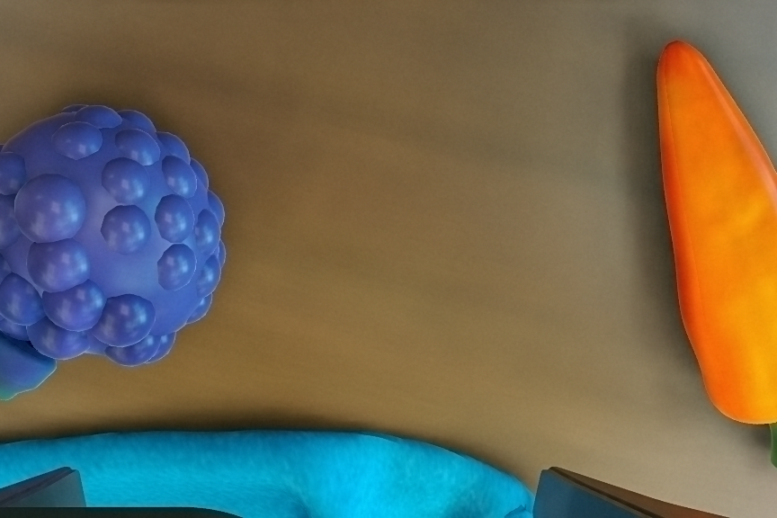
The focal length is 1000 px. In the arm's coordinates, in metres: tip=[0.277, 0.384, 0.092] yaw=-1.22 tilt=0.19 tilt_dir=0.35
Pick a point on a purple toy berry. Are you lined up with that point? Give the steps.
Purple toy berry: at (78, 194)
Going straight down, the gripper lands at: (307, 248)
Error right in the picture ~ -0.044 m
Error up in the picture ~ 0.032 m
Picture right, in the arm's axes = (cos(yaw), sin(yaw)) = (cos(-1.22), sin(-1.22)) = (0.344, -0.939)
Picture up, in the arm's axes = (-sin(yaw), cos(yaw)) = (0.939, 0.344)
Move = error right * picture right + error up * picture up = -0.044 * (0.344, -0.939) + 0.032 * (0.939, 0.344) = (0.015, 0.052) m
Target = tip + move = (0.277, 0.384) + (0.015, 0.052) = (0.292, 0.436) m
Length of the move = sqrt(0.015**2 + 0.052**2) = 0.054 m
Lined up (within 0.02 m)? 0.054 >= 0.02, so no
